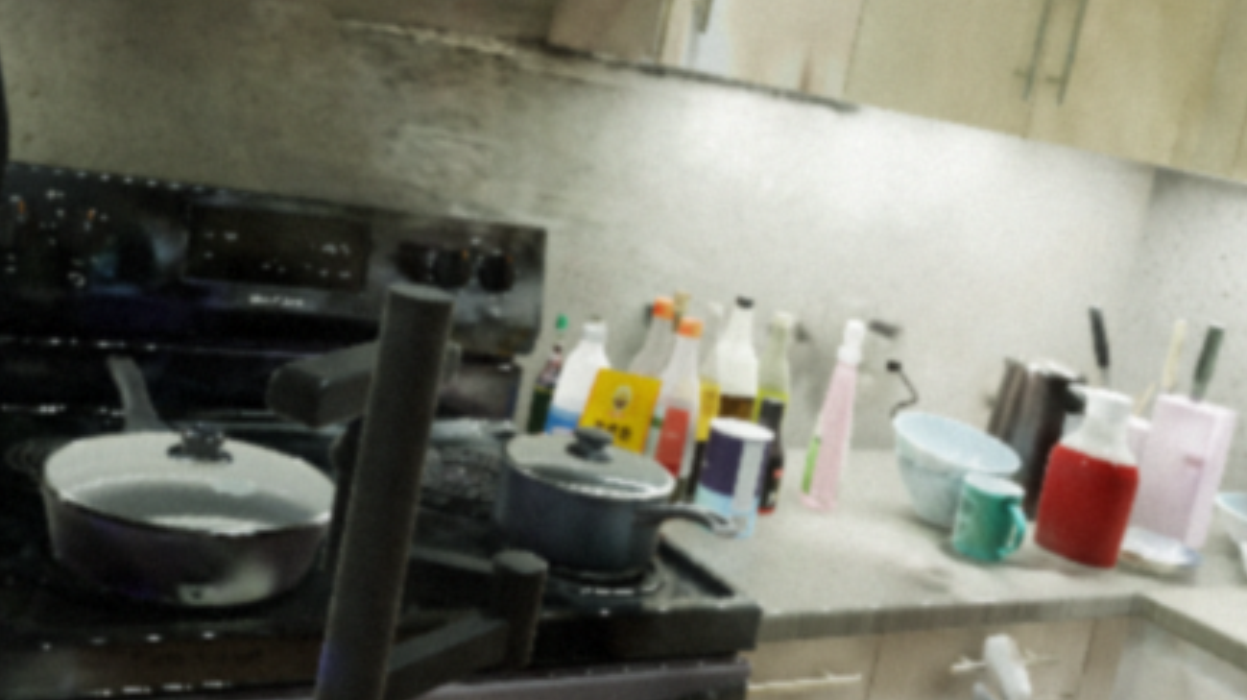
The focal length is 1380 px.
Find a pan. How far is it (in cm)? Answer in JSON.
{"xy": [292, 554], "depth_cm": 119.3}
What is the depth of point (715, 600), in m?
1.416
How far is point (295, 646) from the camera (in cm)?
116.0
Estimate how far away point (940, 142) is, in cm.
238.1
